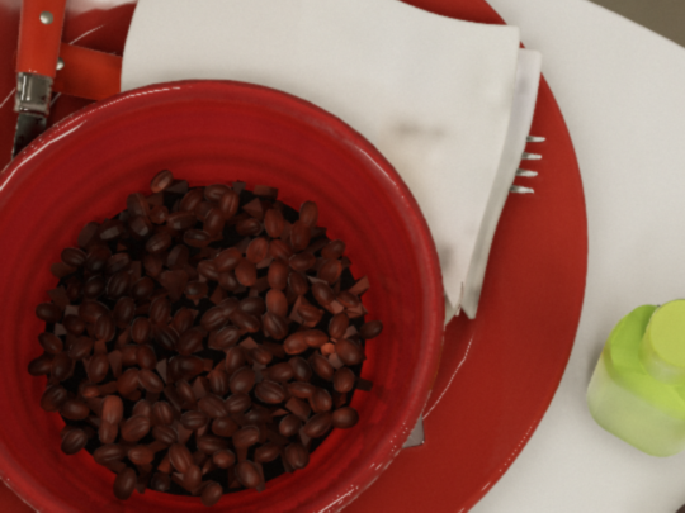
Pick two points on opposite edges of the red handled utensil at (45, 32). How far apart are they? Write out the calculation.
Physical size ≈ 1.5 cm
Edge pixels: (19, 30), (62, 34)
Size in pixels = √((62 - 19)² + (34 - 30)²) = 43 px
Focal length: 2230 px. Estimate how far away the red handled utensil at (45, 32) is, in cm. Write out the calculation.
Depth = focal length · physical size / size in pixels = 2230 · 1.5 / 43 = 77.8 cm
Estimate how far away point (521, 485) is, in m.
0.776
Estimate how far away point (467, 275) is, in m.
0.772
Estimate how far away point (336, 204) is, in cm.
77.1
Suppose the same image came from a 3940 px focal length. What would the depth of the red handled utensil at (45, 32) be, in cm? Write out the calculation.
Depth = focal length · physical size / size in pixels = 3940 · 1.5 / 43 = 137.4 cm
